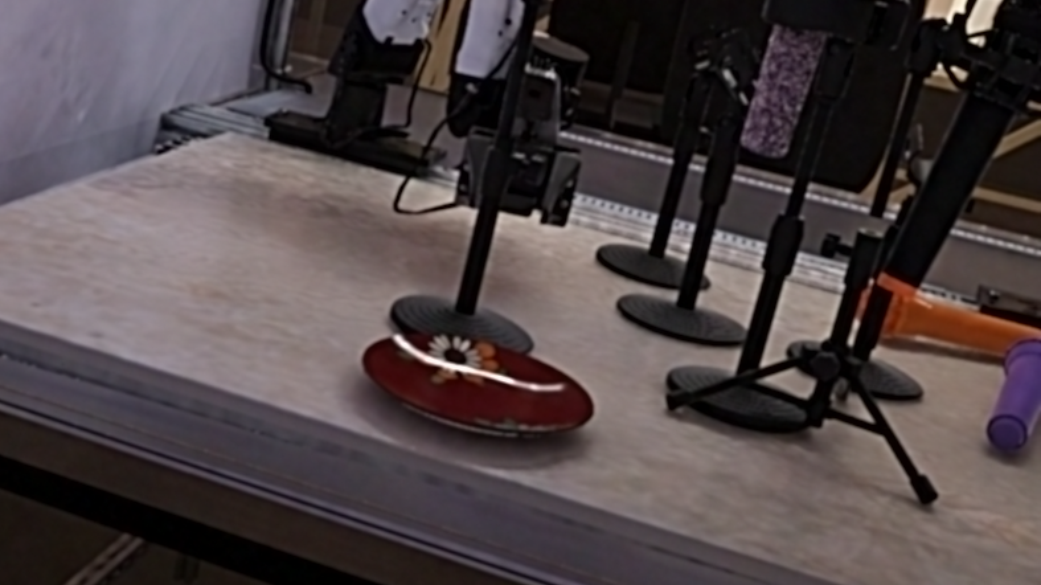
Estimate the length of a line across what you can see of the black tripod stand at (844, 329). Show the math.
True size ≈ 15.0 cm
Edges: (809, 425), (880, 233)
Size in pixels = sqrt((880 - 809)^2 + (425 - 233)^2) = 205 px
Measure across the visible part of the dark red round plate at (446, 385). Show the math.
True size ≈ 16.1 cm
Edges: (361, 359), (593, 411)
Size in pixels = sqrt((593 - 361)^2 + (411 - 359)^2) = 238 px
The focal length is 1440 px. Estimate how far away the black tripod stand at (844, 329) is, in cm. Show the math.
Depth = focal length * true size / size in pixels = 1440 * 15.0 / 205 = 105.4 cm
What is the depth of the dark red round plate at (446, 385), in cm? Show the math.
Depth = focal length * true size / size in pixels = 1440 * 16.1 / 238 = 97.4 cm
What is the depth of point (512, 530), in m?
0.86
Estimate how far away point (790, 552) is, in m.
0.85
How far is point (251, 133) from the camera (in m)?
1.67
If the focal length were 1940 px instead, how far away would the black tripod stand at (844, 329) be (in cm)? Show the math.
Depth = focal length * true size / size in pixels = 1940 * 15.0 / 205 = 142.0 cm
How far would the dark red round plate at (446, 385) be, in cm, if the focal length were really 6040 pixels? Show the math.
Depth = focal length * true size / size in pixels = 6040 * 16.1 / 238 = 408.6 cm
